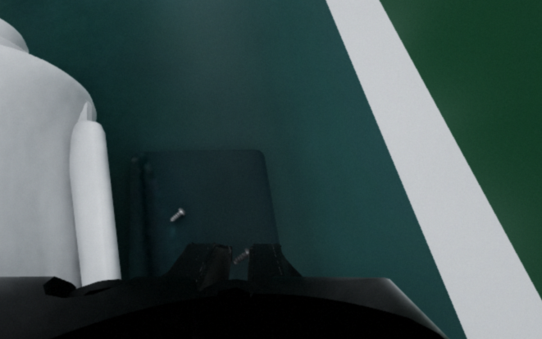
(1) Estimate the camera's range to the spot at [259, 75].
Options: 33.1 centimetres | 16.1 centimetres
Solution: 16.1 centimetres
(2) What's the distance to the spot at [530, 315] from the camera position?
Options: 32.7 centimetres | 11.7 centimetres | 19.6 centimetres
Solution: 11.7 centimetres
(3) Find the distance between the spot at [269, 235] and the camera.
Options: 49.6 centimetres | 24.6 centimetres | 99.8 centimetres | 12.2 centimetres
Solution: 12.2 centimetres
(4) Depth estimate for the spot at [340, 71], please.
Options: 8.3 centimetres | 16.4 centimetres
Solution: 16.4 centimetres
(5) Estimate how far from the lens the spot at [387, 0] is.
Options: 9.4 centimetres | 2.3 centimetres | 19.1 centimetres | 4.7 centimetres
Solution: 19.1 centimetres
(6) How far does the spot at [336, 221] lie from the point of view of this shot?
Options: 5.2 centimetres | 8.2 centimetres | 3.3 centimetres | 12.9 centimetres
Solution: 12.9 centimetres
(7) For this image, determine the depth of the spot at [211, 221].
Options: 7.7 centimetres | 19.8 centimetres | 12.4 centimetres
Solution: 12.4 centimetres
